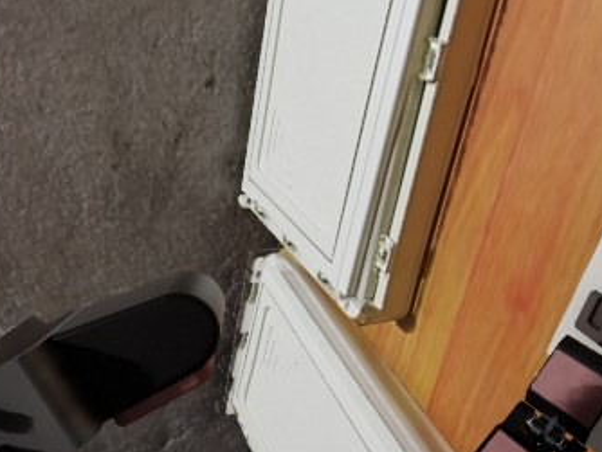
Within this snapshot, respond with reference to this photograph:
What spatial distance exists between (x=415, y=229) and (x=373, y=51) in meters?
0.115

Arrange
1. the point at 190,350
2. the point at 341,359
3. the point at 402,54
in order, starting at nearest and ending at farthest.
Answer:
1. the point at 190,350
2. the point at 402,54
3. the point at 341,359

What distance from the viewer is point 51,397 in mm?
92

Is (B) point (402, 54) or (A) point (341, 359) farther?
(A) point (341, 359)

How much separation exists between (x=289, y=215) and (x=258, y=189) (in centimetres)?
6.4

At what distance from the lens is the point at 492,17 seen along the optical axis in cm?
29.6

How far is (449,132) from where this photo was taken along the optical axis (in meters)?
0.319

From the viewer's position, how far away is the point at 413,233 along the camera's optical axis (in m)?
0.342

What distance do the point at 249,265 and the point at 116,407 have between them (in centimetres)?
43.4

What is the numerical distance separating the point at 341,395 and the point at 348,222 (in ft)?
0.417

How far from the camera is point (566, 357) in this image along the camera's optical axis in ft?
0.654

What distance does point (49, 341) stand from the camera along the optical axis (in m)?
0.096

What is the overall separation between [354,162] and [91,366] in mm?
266

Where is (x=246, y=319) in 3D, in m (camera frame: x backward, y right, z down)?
(-0.559, -0.057, 0.099)

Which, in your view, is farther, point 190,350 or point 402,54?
point 402,54

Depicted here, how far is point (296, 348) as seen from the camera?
44.0 centimetres

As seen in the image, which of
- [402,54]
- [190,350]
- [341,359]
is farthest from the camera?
[341,359]

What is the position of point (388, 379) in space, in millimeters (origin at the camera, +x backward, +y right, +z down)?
(-399, 67, 116)

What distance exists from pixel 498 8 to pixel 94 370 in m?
0.289

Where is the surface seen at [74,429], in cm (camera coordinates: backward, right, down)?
(-9.3, -3.9, 3.5)

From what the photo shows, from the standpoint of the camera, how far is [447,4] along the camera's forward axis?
0.289m

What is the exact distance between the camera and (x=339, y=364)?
1.297ft
